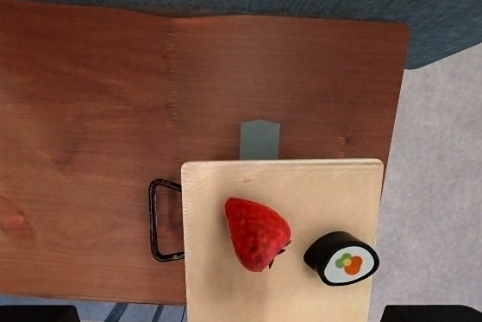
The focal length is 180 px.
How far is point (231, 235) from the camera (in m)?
0.12
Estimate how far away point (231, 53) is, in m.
0.23
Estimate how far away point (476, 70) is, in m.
0.86
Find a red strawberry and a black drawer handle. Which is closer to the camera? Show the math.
Red strawberry: at (260, 224), depth ≈ 10.7 cm
Black drawer handle: at (164, 259), depth ≈ 22.0 cm
Depths: 10.7 < 22.0
Answer: red strawberry
